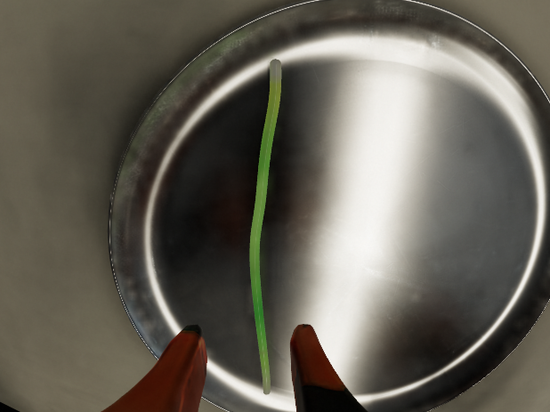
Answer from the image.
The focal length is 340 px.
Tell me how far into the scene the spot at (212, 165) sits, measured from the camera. 15.6 centimeters
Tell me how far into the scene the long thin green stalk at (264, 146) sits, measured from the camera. 14.6 centimeters
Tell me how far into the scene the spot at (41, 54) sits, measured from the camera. 13.9 centimeters
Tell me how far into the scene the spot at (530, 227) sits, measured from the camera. 16.1 centimeters
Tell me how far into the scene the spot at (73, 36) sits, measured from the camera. 13.6 centimeters
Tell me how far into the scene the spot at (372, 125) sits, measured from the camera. 14.8 centimeters
